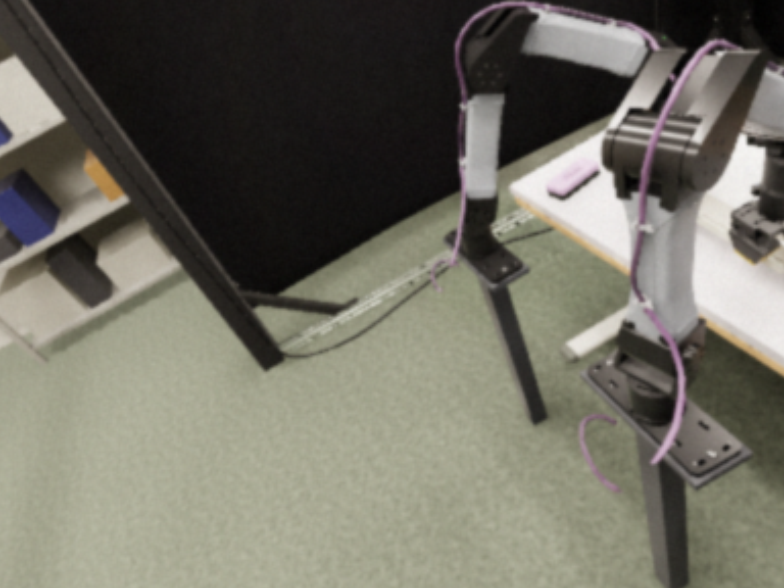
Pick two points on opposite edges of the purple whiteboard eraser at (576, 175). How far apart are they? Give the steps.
Real span ≈ 11.8 cm
Edge pixels: (550, 195), (596, 161)
Span in pixels = √((596 - 550)² + (195 - 161)²) = 57 px
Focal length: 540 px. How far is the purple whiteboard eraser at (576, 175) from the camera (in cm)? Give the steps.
Distance = focal length · real span / span in pixels = 540 · 11.8 / 57 = 111.8 cm
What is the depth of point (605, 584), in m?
1.107
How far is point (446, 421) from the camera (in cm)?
154.3
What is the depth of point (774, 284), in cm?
78.3
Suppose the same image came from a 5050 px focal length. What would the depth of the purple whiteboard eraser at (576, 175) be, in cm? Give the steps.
Distance = focal length · real span / span in pixels = 5050 · 11.8 / 57 = 1045.4 cm
